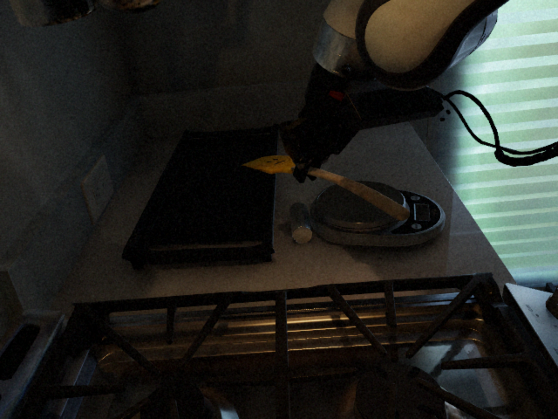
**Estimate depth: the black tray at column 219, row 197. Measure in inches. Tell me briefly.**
Somewhere near 37.2 inches.

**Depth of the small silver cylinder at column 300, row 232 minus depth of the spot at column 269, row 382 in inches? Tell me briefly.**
About 11.4 inches further away.

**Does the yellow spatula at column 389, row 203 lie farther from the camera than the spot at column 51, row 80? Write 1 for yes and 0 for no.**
0

